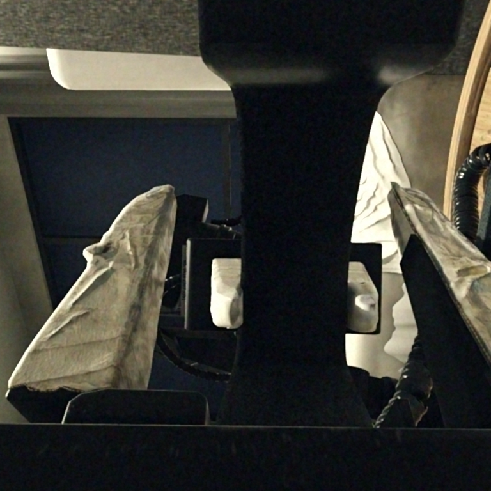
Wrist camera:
depth to the surface at (466, 143):
0.315 meters
TCP to the surface at (187, 284) along tool axis:
0.025 meters
the surface at (199, 204) depth:
0.312 meters
the surface at (466, 143) lateral offset from the jaws:
right: 0.161 meters
side shift to align with the surface at (187, 284):
left: 0.041 meters
the surface at (199, 204) sideways correction:
left: 0.048 meters
